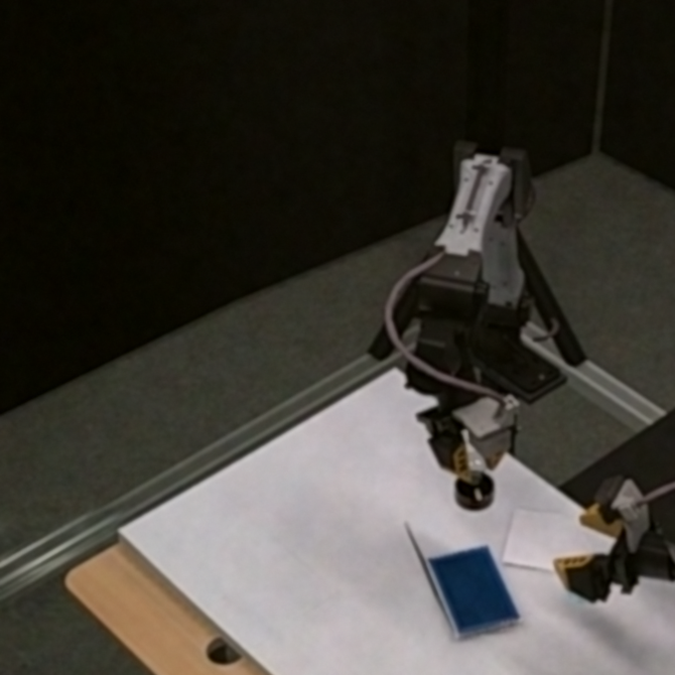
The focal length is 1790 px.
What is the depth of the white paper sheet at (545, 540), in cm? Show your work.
True size: about 11.5 cm
Endpoints: (508, 534), (593, 548)
Size in the image = sqrt((593 - 508)^2 + (548 - 534)^2) = 86 px
Distance from the camera = focal length * true size / size in the image = 1790 * 11.5 / 86 = 239.4 cm
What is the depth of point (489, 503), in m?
2.296
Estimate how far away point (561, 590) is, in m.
2.338
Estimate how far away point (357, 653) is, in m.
2.242
